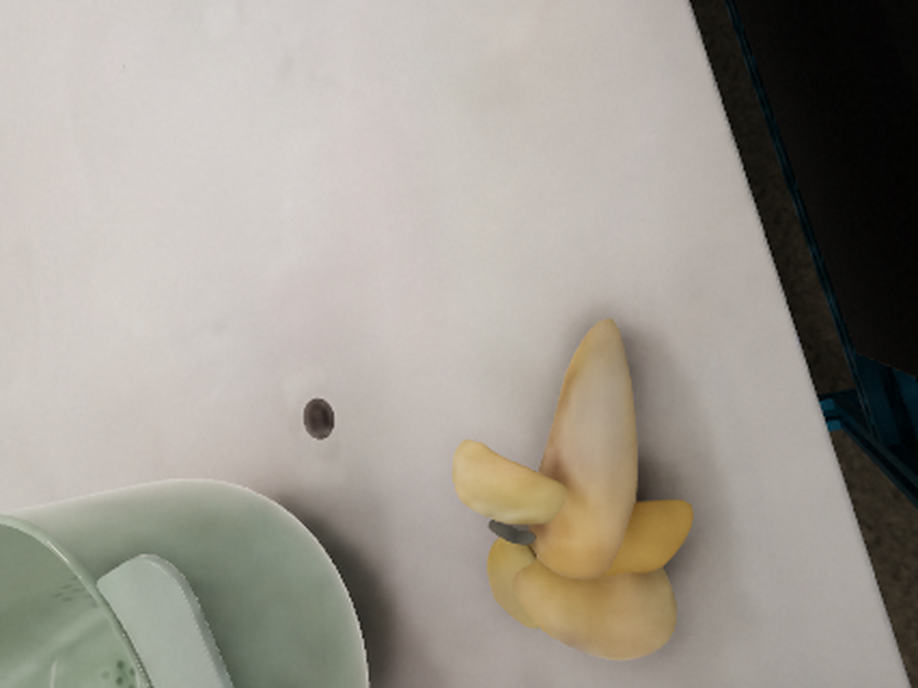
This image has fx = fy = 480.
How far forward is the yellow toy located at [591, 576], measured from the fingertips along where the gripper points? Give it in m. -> 0.055 m.
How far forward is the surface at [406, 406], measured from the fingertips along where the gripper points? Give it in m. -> 0.117 m.
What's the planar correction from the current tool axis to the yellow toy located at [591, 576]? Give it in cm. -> Right: 1.3 cm; down: 1.2 cm.
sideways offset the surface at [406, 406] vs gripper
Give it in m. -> Left: 0.059 m.
